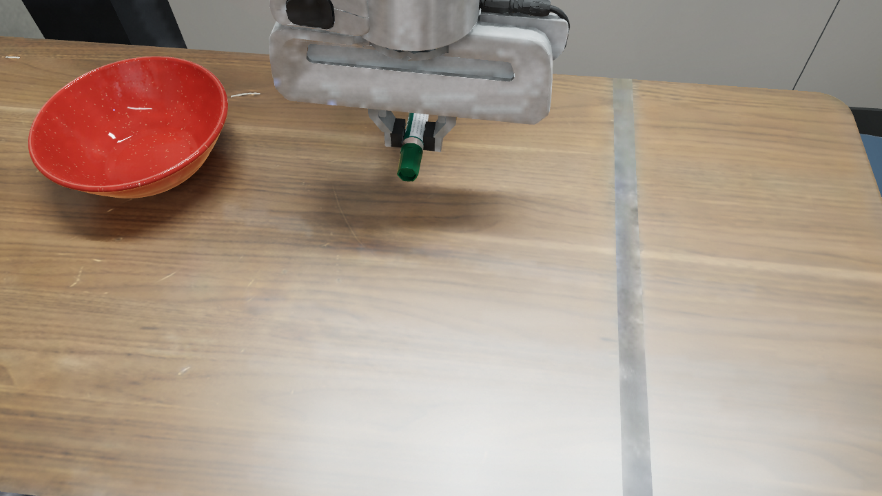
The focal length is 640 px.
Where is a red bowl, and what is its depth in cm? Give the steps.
Location: (133, 122)
Edge pixels: (31, 127), (223, 127)
Apparent span = 223 − 31 = 192 px
True span ≈ 16.5 cm
Depth = focal length × true span ÷ apparent span = 640 × 16.5 ÷ 192 = 55.0 cm
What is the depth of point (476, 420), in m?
0.440
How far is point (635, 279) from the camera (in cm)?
50.5
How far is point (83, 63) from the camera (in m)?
0.675
